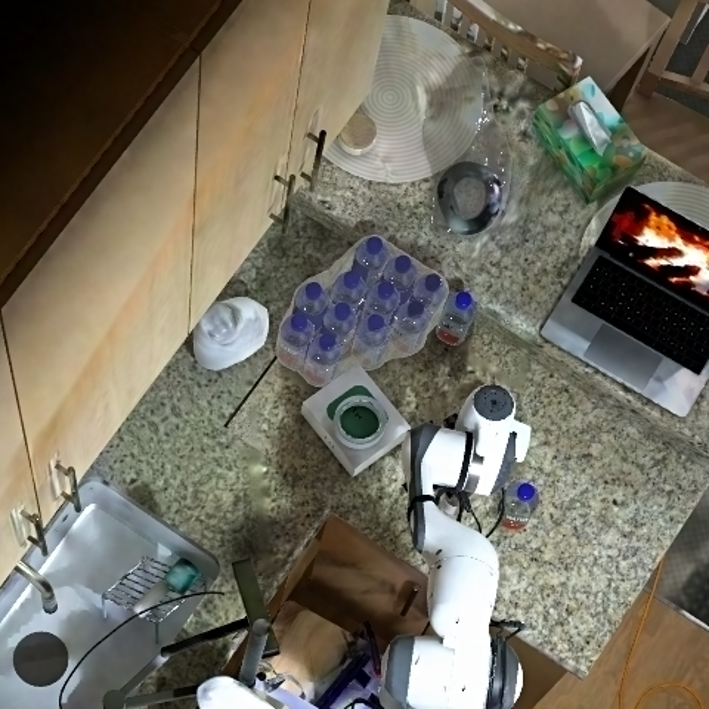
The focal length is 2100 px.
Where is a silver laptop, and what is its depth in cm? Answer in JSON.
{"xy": [641, 253], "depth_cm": 399.2}
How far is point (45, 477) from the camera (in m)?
3.192
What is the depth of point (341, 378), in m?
4.036
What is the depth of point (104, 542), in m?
4.222
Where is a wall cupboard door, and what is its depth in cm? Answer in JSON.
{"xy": [117, 281], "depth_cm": 287.1}
